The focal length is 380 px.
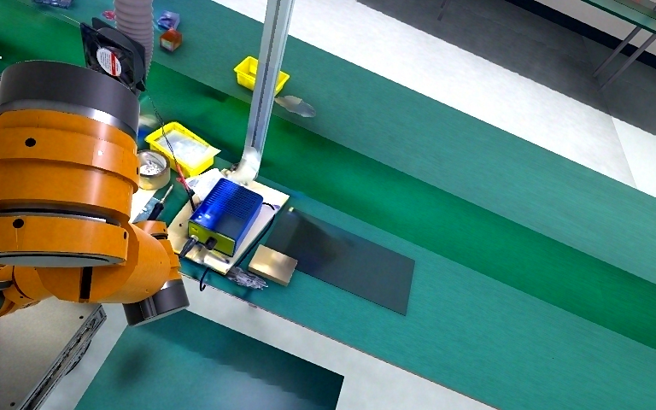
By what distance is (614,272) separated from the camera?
1.284 metres

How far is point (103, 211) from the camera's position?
0.363m

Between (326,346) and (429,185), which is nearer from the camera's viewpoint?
(429,185)

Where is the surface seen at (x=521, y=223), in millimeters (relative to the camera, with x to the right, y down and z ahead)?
(662, 63, 1299)

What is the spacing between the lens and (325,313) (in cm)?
90.3

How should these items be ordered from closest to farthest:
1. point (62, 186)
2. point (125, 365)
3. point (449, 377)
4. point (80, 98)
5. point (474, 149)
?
point (62, 186)
point (80, 98)
point (449, 377)
point (125, 365)
point (474, 149)

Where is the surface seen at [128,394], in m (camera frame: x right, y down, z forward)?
(-0.523, 0.496, 0.995)

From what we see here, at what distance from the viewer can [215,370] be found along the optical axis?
1.087 m

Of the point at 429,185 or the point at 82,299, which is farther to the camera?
the point at 429,185

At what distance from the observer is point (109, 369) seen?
3.334 ft

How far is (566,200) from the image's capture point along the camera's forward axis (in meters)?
1.455

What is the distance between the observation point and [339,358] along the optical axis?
5.374 feet

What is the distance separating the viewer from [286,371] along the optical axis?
3.732ft

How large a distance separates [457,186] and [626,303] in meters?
0.639

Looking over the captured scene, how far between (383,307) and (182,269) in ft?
1.617

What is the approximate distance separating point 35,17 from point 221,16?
625 mm

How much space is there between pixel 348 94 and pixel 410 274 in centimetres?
76.8
